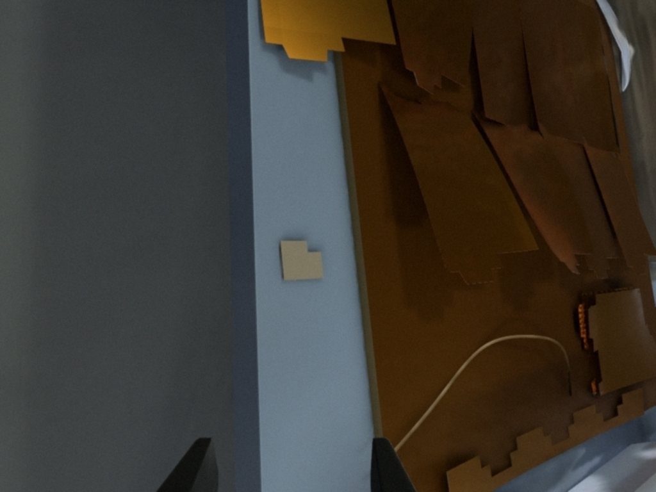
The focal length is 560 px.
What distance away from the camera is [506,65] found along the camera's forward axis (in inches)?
17.29

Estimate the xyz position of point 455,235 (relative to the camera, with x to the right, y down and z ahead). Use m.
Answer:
(0.071, -0.006, 0.314)

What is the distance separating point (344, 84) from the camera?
0.322 m

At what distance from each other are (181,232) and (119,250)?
0.408 feet

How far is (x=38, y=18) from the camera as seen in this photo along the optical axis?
3.112ft

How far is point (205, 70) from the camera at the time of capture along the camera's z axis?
1.151 m

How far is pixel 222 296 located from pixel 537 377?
2.548 ft

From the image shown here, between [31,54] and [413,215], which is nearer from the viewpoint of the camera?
[413,215]

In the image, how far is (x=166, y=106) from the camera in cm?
108.0

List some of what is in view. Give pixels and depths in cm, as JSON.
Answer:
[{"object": "small beige scrap", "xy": [305, 268], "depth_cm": 29.0}, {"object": "thin curved strand", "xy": [566, 357], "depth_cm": 41.5}, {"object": "jagged orange-brown scrap", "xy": [457, 476], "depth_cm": 32.6}]

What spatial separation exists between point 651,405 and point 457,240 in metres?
0.356

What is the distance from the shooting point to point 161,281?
1.020m

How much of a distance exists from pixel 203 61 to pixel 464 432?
100.3 centimetres

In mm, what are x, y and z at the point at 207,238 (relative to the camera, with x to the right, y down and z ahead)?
(-236, -14, 1094)

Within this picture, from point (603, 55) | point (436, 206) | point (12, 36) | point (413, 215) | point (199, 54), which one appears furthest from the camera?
point (199, 54)

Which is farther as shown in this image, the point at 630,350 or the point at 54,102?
the point at 54,102

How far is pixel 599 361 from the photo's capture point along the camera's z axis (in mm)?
464

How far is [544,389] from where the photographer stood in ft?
1.352
